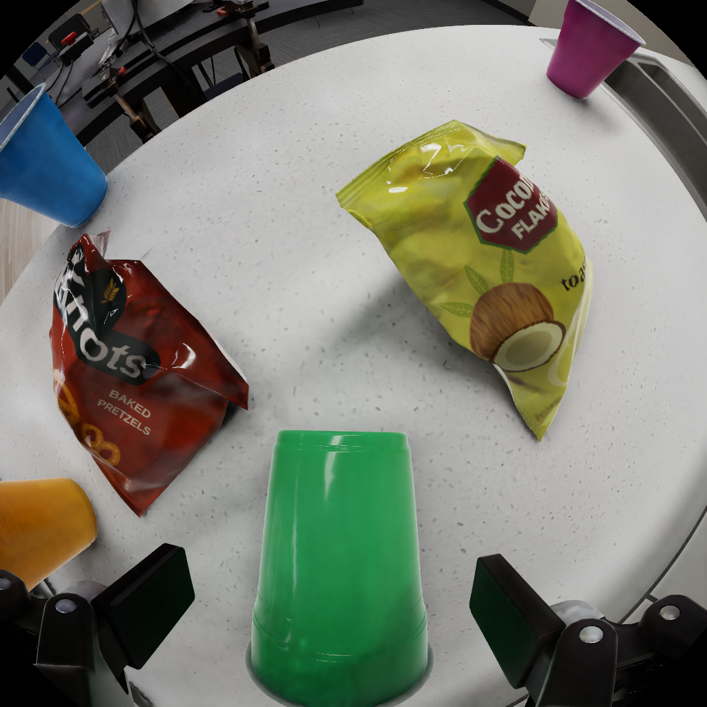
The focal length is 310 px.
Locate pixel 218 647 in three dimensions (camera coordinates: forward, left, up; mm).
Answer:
(138, 101, -219)

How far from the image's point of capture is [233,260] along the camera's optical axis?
0.171 metres

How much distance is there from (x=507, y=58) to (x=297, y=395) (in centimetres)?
41.8

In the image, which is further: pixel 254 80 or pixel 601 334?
pixel 254 80

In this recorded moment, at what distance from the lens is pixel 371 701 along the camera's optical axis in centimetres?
6.2

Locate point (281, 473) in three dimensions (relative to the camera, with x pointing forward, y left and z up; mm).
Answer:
(106, 27, -44)

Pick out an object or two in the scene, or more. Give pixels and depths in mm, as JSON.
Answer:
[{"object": "purple plastic cup", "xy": [578, 90], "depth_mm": 182}, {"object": "green plastic cup", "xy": [353, 488], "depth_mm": 97}, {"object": "yellow snack bag", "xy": [469, 216], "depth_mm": 108}, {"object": "blue plastic cup", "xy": [72, 197], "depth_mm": 147}, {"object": "red snack bag", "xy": [134, 384], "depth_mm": 119}]

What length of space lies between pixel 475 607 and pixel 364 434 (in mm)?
69

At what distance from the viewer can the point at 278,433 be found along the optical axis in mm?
119

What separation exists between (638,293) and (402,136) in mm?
222

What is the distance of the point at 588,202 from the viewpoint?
0.582 feet

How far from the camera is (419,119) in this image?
7.29 inches

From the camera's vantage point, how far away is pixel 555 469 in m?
0.154

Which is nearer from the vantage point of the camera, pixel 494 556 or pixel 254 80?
pixel 494 556

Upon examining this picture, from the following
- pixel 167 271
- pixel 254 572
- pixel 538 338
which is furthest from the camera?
pixel 167 271

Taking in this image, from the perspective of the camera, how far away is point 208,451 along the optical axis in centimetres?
15.8

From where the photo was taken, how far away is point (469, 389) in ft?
0.528

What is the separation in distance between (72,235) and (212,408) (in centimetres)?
22.4
